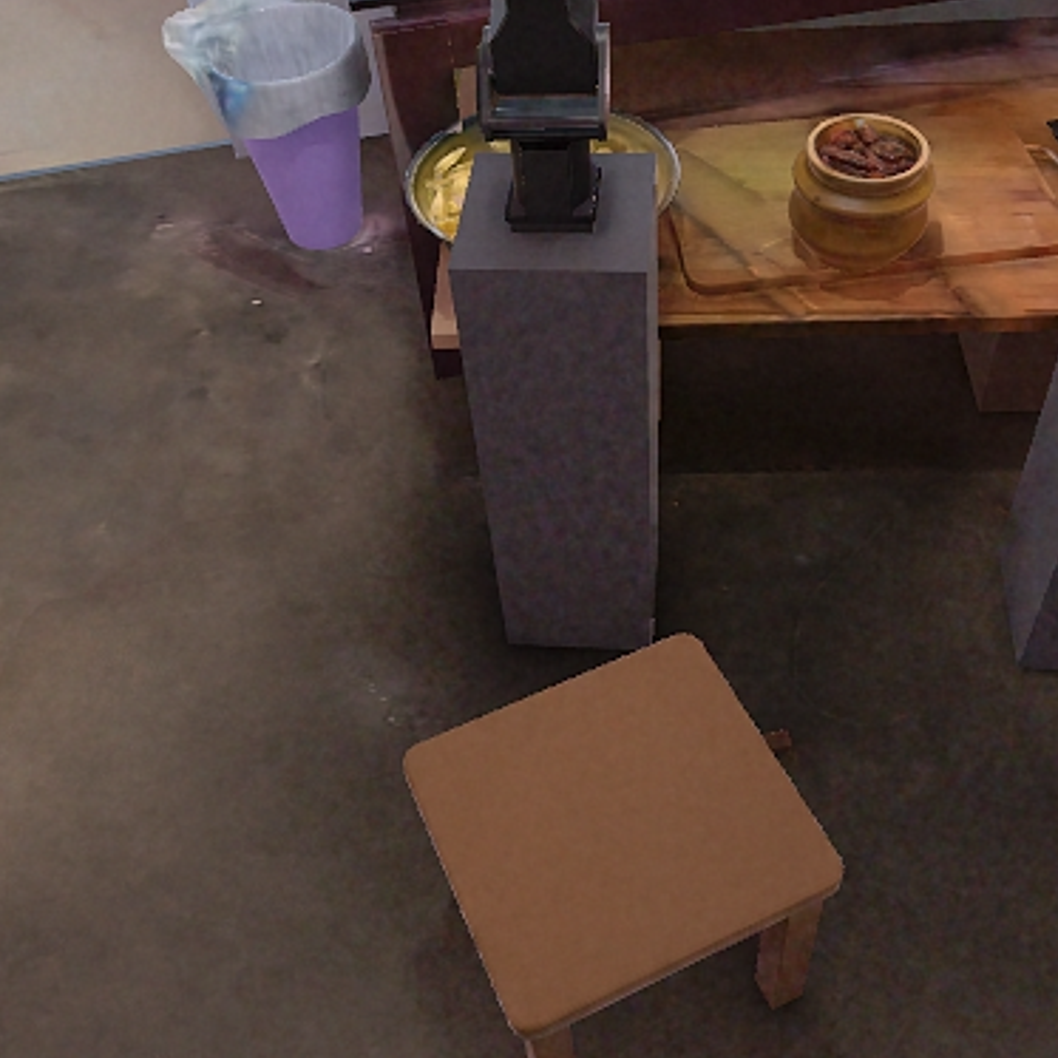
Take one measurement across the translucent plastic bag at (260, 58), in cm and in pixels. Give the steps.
Actual size: about 19.5 cm
Edge pixels: (207, 97), (333, 5)
Apparent size = sqrt((333 - 207)^2 + (97 - 5)^2) = 156 px
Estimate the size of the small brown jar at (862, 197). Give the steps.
Actual size: about 14.4 cm
Edge pixels: (862, 113), (862, 271)
Apparent size = 271 - 113 = 158 px
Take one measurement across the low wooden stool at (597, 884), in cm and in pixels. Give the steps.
Actual size: about 23.9 cm
Edge pixels: (473, 937), (802, 798)
Apparent size = sqrt((802 - 473)^2 + (937 - 798)^2) = 357 px
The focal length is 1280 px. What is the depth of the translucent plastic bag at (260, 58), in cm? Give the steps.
Depth = focal length * actual size / apparent size = 1280 * 19.5 / 156 = 160.0 cm
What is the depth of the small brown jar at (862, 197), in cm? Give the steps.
Depth = focal length * actual size / apparent size = 1280 * 14.4 / 158 = 116.7 cm
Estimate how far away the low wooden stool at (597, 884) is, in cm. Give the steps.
Depth = focal length * actual size / apparent size = 1280 * 23.9 / 357 = 85.7 cm
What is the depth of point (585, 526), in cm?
110.2
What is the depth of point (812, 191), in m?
1.14
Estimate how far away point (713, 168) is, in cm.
131.1
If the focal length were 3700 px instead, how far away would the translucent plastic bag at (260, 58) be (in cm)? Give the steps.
Depth = focal length * actual size / apparent size = 3700 * 19.5 / 156 = 462.5 cm
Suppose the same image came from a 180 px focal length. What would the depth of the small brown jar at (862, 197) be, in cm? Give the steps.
Depth = focal length * actual size / apparent size = 180 * 14.4 / 158 = 16.4 cm
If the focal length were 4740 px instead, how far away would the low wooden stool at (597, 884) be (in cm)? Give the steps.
Depth = focal length * actual size / apparent size = 4740 * 23.9 / 357 = 317.3 cm
